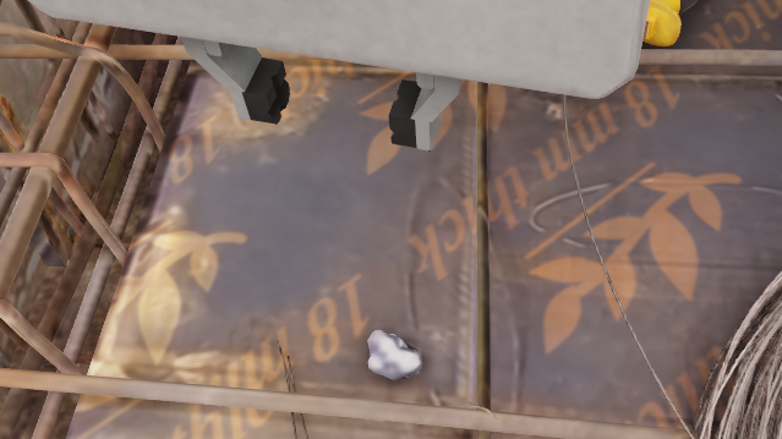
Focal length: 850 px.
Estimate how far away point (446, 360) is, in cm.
51.0
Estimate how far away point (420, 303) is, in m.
0.531
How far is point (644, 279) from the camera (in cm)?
52.8
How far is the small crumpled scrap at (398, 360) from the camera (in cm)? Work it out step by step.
True size ≈ 3.5 cm
Opposite edges: (368, 345), (420, 371)
Size in the image = √((420 − 368)² + (371 − 345)²) = 58 px
Depth = focal length × true size / size in the image = 850 × 3.5 / 58 = 51.3 cm
